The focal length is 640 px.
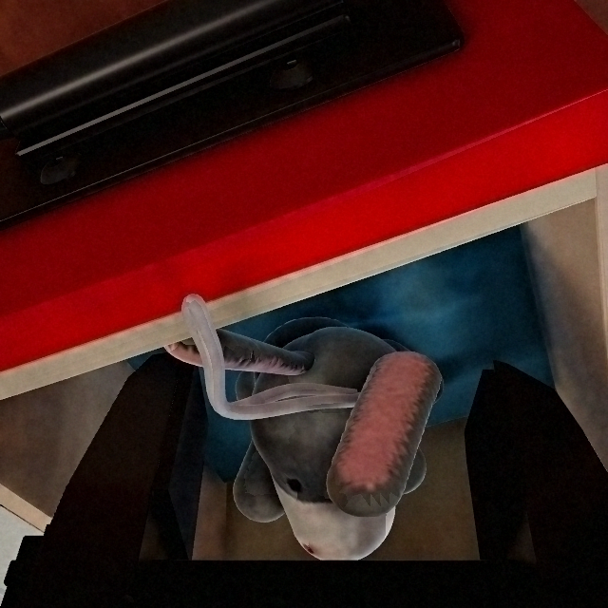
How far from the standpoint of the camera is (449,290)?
151 millimetres

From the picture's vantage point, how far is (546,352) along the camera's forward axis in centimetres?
16.6

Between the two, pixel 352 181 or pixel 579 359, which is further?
pixel 579 359

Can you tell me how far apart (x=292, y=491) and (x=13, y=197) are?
0.07 meters

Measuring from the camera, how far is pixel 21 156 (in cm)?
10.6

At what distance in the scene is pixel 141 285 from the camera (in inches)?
3.23

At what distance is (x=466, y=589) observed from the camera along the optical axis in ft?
0.31

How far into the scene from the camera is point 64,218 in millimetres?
94

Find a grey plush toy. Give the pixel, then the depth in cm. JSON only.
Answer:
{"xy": [319, 378], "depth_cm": 10.9}

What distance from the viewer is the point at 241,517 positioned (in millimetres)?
191

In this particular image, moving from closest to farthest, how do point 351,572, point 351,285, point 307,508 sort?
1. point 351,572
2. point 307,508
3. point 351,285

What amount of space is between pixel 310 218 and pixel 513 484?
0.170 ft

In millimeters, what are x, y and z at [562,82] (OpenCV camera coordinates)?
(29, -25, 71)

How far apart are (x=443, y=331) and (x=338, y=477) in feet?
0.28

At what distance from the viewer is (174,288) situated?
83 mm

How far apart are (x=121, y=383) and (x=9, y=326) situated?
0.08 m

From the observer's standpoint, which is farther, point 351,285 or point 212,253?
point 351,285

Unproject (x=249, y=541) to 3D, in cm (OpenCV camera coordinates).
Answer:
(-1.6, 6.9, 18.5)
